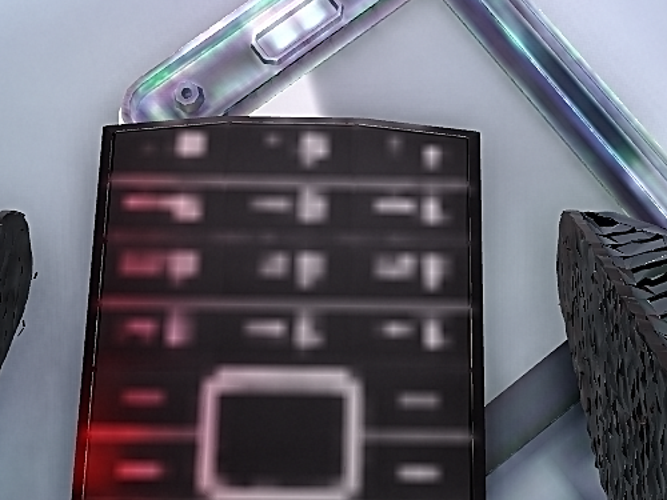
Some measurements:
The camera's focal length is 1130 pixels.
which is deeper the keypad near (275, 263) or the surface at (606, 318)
the keypad near (275, 263)

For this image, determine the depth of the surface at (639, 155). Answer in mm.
about 151 mm

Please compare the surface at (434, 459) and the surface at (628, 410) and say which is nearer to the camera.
the surface at (628, 410)

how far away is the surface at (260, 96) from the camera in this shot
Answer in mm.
about 155 mm

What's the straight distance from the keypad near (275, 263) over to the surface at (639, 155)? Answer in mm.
about 51 mm

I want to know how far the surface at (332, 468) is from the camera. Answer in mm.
about 138 mm

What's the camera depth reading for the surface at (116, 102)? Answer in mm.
about 157 mm

